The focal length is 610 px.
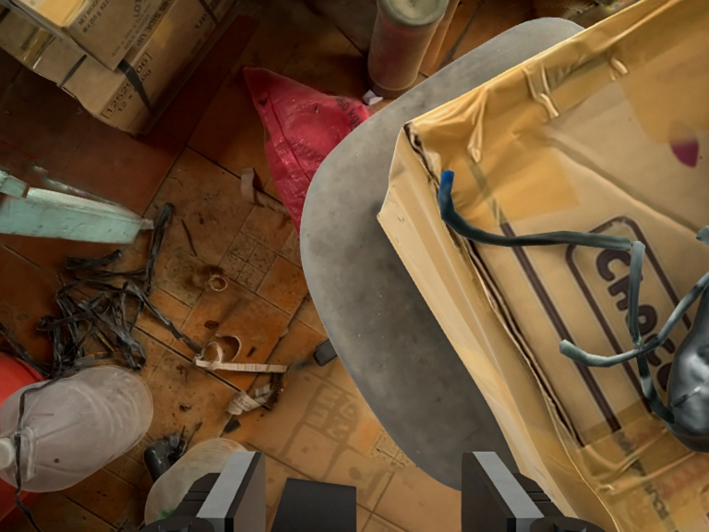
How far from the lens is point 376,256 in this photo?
58.1 cm

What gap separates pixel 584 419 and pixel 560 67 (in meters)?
0.133

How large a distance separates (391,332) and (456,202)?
1.183 feet

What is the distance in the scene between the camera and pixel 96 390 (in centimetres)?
103.7

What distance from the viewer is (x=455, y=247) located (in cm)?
23.9

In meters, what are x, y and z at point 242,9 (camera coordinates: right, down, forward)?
(-0.227, -0.519, 1.231)

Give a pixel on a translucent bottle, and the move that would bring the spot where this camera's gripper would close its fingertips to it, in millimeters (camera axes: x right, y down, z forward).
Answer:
[48,429], offset (-460, 192, 766)

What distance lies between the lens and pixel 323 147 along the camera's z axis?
102.7 centimetres

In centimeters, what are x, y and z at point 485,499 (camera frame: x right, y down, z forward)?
(2.6, 4.6, 12.0)

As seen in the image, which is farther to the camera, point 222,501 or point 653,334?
point 653,334

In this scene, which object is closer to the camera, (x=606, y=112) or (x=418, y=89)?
(x=606, y=112)

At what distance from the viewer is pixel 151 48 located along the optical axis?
41.71 inches

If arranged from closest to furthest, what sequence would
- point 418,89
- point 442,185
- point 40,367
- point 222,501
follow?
point 222,501 < point 442,185 < point 418,89 < point 40,367

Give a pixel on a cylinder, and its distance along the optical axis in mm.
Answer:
[405,27], 875 mm

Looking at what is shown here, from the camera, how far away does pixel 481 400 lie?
1.910 ft

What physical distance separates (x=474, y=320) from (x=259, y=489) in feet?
0.612

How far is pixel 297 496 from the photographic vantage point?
113.7cm

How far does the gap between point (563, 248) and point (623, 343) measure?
0.042 meters

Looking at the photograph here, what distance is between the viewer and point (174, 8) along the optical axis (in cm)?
104.3
